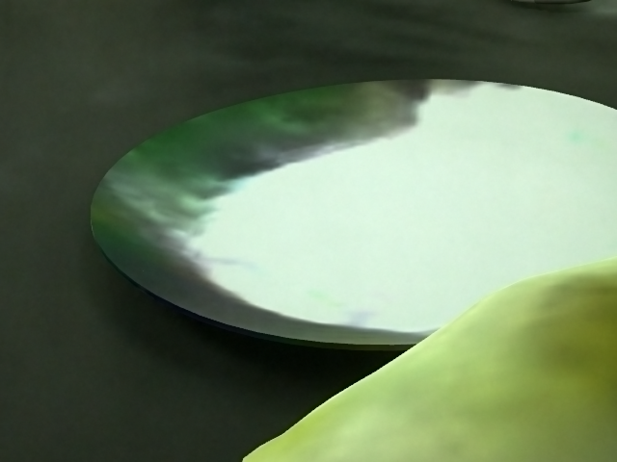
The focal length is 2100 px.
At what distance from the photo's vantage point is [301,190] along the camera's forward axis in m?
0.703

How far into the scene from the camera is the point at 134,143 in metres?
0.756

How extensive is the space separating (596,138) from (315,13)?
7.41 inches

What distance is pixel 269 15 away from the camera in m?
0.870

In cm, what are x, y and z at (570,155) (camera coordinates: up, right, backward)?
(2.6, 8.9, -71.3)

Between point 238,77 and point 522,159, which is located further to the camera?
point 238,77

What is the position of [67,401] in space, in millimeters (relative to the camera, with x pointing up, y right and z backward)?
(-48, -68, -591)

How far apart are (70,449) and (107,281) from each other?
0.100 m

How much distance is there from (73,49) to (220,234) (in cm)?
20.3

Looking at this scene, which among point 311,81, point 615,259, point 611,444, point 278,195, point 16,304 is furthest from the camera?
point 311,81

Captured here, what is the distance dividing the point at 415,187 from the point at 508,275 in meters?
0.074

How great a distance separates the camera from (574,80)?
0.784 metres

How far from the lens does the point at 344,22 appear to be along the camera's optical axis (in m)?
0.857

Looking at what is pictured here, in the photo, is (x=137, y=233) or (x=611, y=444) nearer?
(x=611, y=444)

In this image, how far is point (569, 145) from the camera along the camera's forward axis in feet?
2.357

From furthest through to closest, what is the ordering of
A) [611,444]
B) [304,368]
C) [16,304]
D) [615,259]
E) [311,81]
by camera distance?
[311,81]
[16,304]
[304,368]
[615,259]
[611,444]

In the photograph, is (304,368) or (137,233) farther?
(137,233)

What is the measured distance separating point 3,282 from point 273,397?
0.119 meters

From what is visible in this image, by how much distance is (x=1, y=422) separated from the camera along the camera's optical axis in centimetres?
58.3

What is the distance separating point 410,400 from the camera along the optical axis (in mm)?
382

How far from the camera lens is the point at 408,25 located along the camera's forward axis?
849mm

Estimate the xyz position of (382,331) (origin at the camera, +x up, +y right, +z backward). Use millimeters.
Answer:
(-29, 21, -599)

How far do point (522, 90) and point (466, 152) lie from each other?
43mm
